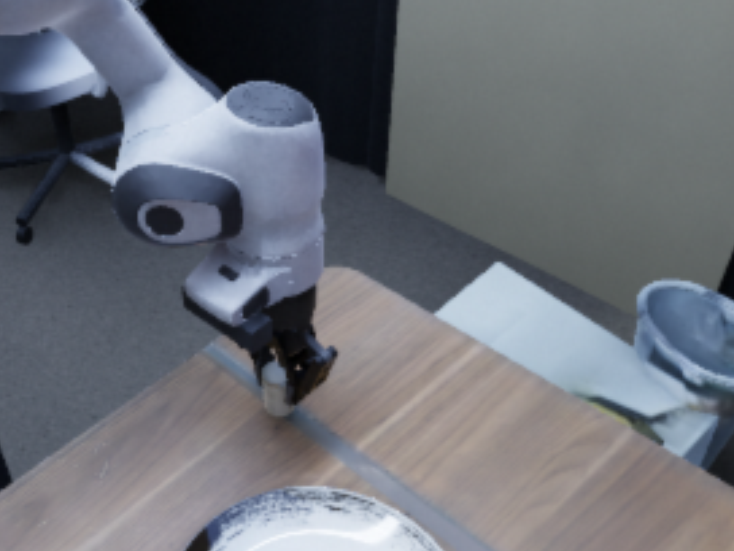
How much distance separates the camera from the surface at (x=541, y=41)?
(A) 2.16 m (B) 3.79 m
(A) 2.16 m

Please report the distance between the lens and the surface at (x=522, y=217).
(A) 22.56 m (B) 5.14 m (C) 2.45 m (D) 10.77 m
(C) 2.45 m

Is the surface at (x=662, y=363) or is the surface at (x=613, y=244) the farther one from the camera?
(A) the surface at (x=662, y=363) (B) the surface at (x=613, y=244)
(B) the surface at (x=613, y=244)

Next: depth of the surface at (x=535, y=176) minus depth of the surface at (x=557, y=311).
(A) 0.38 m (B) 0.04 m (C) 0.19 m (D) 0.09 m
(A) 0.38 m

I'd like the distance from the camera to the surface at (x=314, y=1).
(A) 2.60 m (B) 4.41 m
(A) 2.60 m

